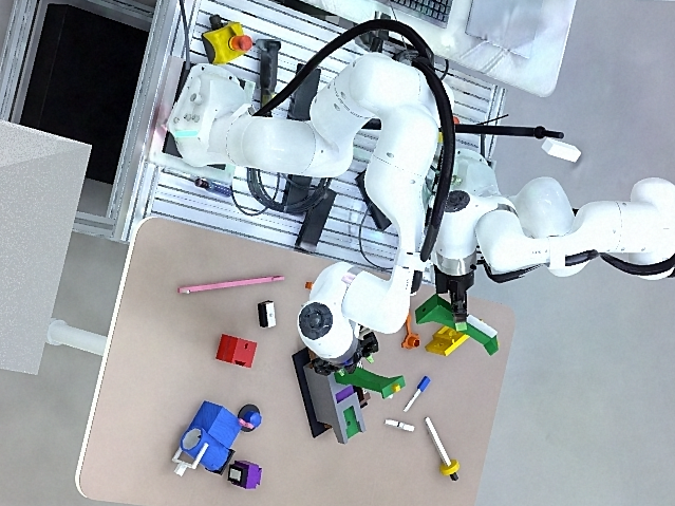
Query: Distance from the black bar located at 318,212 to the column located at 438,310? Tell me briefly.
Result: Straight line: 0.4 metres.
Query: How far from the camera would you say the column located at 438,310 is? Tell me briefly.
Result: I'd estimate 4.0 metres.
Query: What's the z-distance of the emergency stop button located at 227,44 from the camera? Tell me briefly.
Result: It's about 4.0 metres away.
